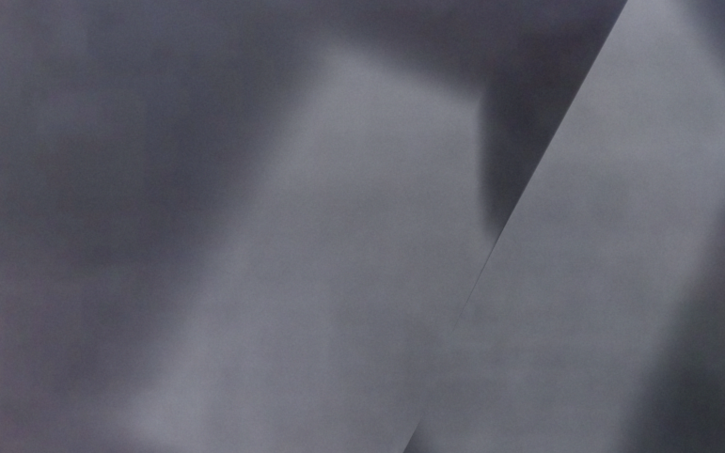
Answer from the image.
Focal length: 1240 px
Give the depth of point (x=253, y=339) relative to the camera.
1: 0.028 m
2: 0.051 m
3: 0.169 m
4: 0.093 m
4
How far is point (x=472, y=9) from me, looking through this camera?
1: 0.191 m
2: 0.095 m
2
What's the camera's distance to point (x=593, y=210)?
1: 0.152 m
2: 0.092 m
2
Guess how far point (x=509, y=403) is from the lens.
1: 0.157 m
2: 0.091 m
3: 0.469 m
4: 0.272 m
2
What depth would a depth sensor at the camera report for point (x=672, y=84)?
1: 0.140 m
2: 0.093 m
2
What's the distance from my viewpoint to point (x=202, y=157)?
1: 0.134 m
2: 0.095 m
2
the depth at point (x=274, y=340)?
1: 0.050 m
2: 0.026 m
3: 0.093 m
3
